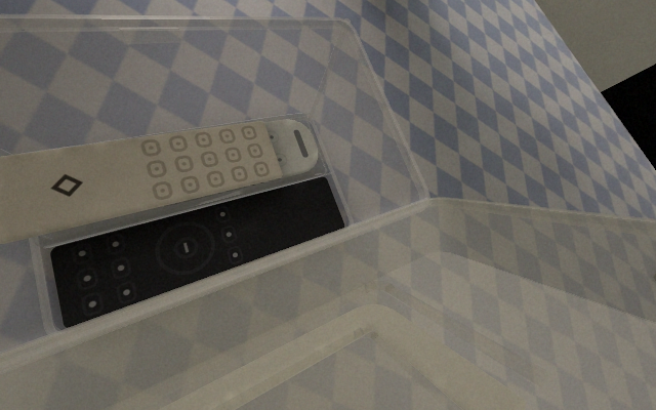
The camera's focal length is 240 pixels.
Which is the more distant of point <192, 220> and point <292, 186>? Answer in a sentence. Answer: Point <292, 186> is further away.
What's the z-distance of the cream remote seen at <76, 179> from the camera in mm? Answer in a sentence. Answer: The depth is 124 millimetres.
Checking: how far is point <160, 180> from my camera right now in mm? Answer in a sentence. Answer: I'd estimate 136 millimetres.
